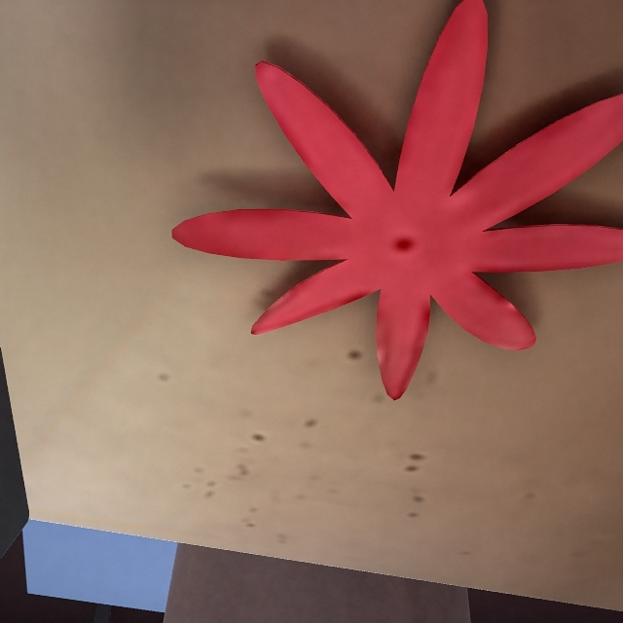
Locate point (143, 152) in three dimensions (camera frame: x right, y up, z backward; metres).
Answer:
(-0.024, 0.023, -0.105)

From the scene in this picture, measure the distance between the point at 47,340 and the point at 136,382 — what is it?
0.75 inches

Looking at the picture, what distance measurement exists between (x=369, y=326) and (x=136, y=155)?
0.050 metres

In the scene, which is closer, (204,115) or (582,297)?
(204,115)

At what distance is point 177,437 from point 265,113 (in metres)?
0.084

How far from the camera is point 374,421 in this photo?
151 millimetres

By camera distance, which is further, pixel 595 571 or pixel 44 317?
pixel 595 571

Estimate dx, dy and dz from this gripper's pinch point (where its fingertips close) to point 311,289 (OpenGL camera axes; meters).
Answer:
(-0.007, 0.016, -0.038)

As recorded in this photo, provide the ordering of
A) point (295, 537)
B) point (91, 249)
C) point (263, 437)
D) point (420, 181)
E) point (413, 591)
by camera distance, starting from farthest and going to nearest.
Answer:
point (413, 591)
point (295, 537)
point (263, 437)
point (91, 249)
point (420, 181)

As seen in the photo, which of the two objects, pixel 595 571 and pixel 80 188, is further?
pixel 595 571

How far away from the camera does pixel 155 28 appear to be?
0.300ft

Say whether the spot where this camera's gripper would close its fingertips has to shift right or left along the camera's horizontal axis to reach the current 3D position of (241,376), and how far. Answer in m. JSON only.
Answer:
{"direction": "left", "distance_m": 0.020}

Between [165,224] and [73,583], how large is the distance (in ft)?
3.153

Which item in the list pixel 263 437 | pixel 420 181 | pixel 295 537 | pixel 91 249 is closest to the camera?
pixel 420 181

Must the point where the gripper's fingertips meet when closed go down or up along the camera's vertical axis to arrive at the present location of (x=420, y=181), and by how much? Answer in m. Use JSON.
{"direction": "up", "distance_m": 0.030}

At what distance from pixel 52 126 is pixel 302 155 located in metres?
0.036

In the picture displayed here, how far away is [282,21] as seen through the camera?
0.295ft

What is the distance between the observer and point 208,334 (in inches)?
5.26

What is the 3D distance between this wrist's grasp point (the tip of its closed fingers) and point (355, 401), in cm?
6.9

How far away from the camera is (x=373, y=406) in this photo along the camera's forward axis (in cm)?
14.7

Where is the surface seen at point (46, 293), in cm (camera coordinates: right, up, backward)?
(-4.6, 0.3, -12.8)

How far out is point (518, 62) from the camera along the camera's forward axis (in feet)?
0.303

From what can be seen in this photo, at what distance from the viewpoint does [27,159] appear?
107 mm

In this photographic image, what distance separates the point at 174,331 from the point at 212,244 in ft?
0.109

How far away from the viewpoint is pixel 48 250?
120 millimetres

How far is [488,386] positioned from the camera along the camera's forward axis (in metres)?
0.141

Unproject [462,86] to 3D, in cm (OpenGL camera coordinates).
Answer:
(1.8, 2.7, -8.8)
